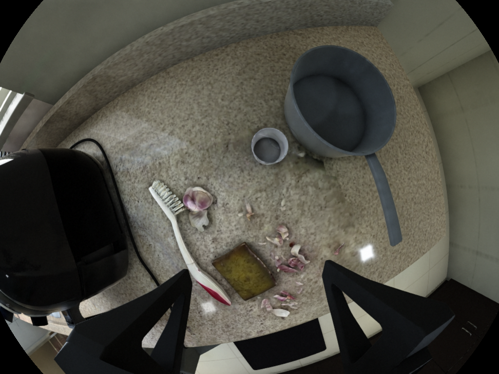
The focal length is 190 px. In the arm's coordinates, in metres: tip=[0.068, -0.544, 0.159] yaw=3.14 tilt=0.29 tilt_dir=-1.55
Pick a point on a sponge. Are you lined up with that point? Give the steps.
Sponge: at (242, 257)
Where the gripper would land: (253, 214)
Offset right in the image ≈ -0.019 m
Offset up in the image ≈ -0.068 m
Image right, in the arm's axes = (cos(yaw), sin(yaw)) = (cos(3.14), sin(3.14)) = (-1.000, 0.002)
Image up, in the arm's axes = (-sin(yaw), cos(yaw)) = (-0.002, -1.000)
Move = offset right * image right + offset up * image up = -0.019 * (-1.000, 0.002) + (-0.068) * (-0.002, -1.000) = (0.019, 0.068) m
Target = tip + move = (0.068, -0.544) + (0.019, 0.068) = (0.087, -0.476) m
Length of the move = sqrt(0.019^2 + 0.068^2) = 0.071 m
Lined up (within 0.02 m)? 0.071 >= 0.02, so no
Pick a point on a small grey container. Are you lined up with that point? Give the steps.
Small grey container: at (265, 149)
Where the gripper would land: (253, 214)
Offset right in the image ≈ 0.024 m
Offset up in the image ≈ 0.103 m
Image right, in the arm's axes = (cos(yaw), sin(yaw)) = (cos(3.14), sin(3.14)) = (-1.000, 0.002)
Image up, in the arm's axes = (-sin(yaw), cos(yaw)) = (-0.002, -1.000)
Move = offset right * image right + offset up * image up = 0.024 * (-1.000, 0.002) + 0.103 * (-0.002, -1.000) = (-0.024, -0.103) m
Target = tip + move = (0.068, -0.544) + (-0.024, -0.103) = (0.044, -0.647) m
Length of the move = sqrt((-0.024)^2 + (-0.103)^2) = 0.106 m
Lined up (within 0.02 m)? 0.106 >= 0.02, so no
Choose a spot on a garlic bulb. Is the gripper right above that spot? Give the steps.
Garlic bulb: at (199, 196)
Where the gripper would land: (253, 214)
Offset right in the image ≈ -0.083 m
Offset up in the image ≈ 0.033 m
Image right, in the arm's axes = (cos(yaw), sin(yaw)) = (cos(3.14), sin(3.14)) = (-1.000, 0.002)
Image up, in the arm's axes = (-sin(yaw), cos(yaw)) = (-0.002, -1.000)
Move = offset right * image right + offset up * image up = -0.083 * (-1.000, 0.002) + 0.033 * (-0.002, -1.000) = (0.083, -0.033) m
Target = tip + move = (0.068, -0.544) + (0.083, -0.033) = (0.151, -0.577) m
Length of the move = sqrt(0.083^2 + (-0.033)^2) = 0.089 m
Lined up (within 0.02 m)? 0.089 >= 0.02, so no
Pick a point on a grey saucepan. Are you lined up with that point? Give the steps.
Grey saucepan: at (342, 123)
Where the gripper would land: (253, 214)
Offset right in the image ≈ 0.163 m
Offset up in the image ≈ 0.149 m
Image right, in the arm's axes = (cos(yaw), sin(yaw)) = (cos(3.14), sin(3.14)) = (-1.000, 0.002)
Image up, in the arm's axes = (-sin(yaw), cos(yaw)) = (-0.002, -1.000)
Move = offset right * image right + offset up * image up = 0.163 * (-1.000, 0.002) + 0.149 * (-0.002, -1.000) = (-0.163, -0.149) m
Target = tip + move = (0.068, -0.544) + (-0.163, -0.149) = (-0.095, -0.693) m
Length of the move = sqrt((-0.163)^2 + (-0.149)^2) = 0.221 m
Lined up (within 0.02 m)? 0.221 >= 0.02, so no
